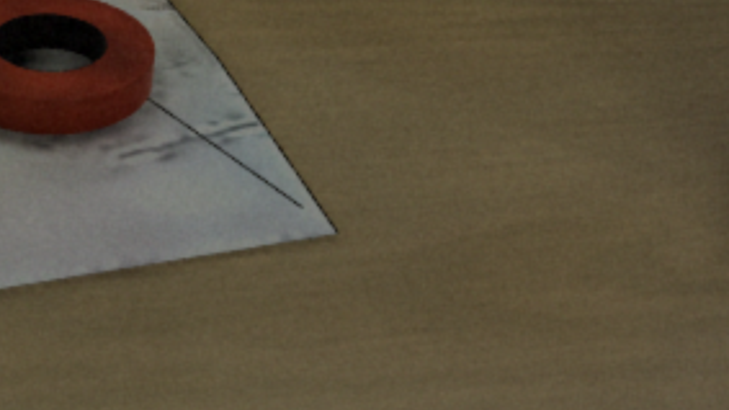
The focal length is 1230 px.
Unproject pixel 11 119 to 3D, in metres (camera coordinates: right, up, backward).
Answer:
(-0.143, 0.034, -0.484)

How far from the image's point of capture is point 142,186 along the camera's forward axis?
0.473 meters

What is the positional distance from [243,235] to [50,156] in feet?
0.287

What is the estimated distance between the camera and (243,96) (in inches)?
21.17

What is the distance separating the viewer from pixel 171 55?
556mm

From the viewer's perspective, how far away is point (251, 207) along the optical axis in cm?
47.5

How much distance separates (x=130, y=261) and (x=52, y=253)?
28 mm

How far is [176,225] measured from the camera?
1.503 feet

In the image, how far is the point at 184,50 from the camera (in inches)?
22.12

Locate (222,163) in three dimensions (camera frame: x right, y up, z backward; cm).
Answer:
(-5.8, 1.7, -49.5)

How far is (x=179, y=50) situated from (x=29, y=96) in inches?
3.91

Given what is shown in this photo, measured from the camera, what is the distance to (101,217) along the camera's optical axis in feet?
1.489

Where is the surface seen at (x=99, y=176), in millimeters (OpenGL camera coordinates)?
(-104, 11, -474)

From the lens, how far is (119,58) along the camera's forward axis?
51.3 cm

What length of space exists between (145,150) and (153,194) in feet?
0.097

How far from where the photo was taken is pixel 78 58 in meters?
0.541
